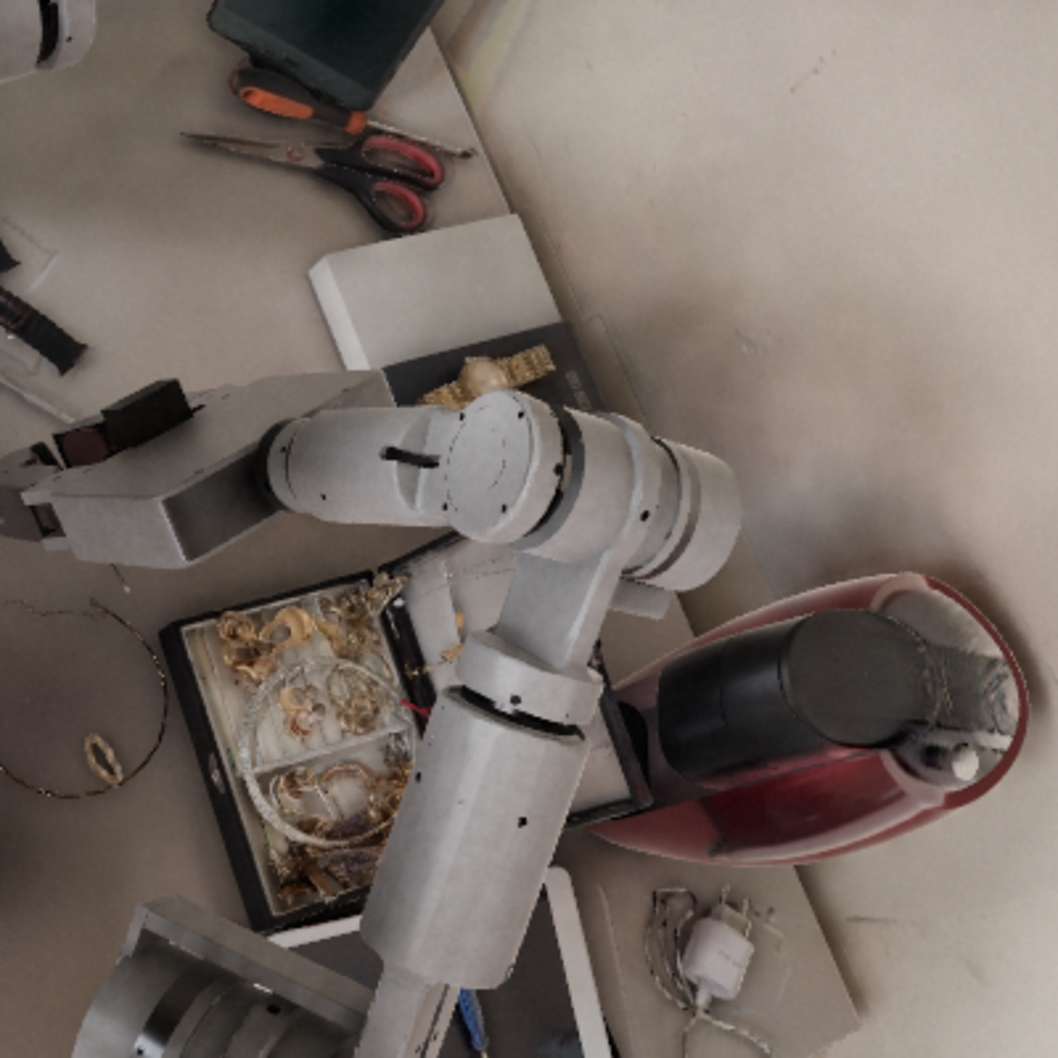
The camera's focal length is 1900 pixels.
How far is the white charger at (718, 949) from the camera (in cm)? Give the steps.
True span ≈ 8.2 cm
Opposite edges: (694, 1018), (733, 910)
Span in the image = sqrt((733 - 694)^2 + (1018 - 910)^2) = 115 px
Distance from the camera = focal length * true span / span in the image = 1900 * 8.2 / 115 = 135.5 cm
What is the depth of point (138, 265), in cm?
131.6
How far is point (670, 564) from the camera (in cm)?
84.7
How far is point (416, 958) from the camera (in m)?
0.836
